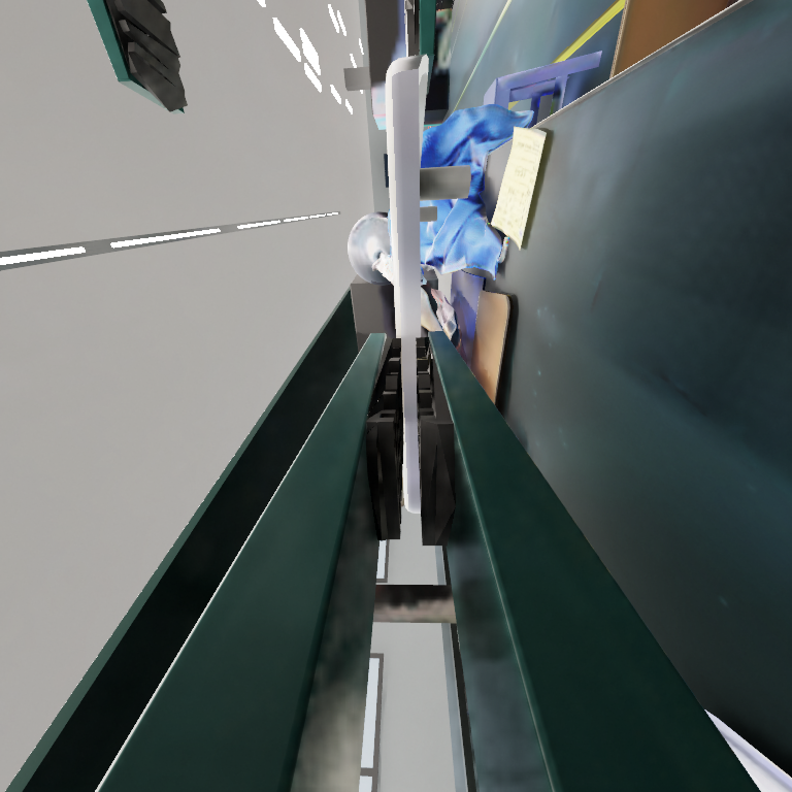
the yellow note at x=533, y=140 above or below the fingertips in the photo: above
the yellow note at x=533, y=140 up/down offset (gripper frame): up 0.129 m
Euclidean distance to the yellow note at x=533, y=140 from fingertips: 0.376 m
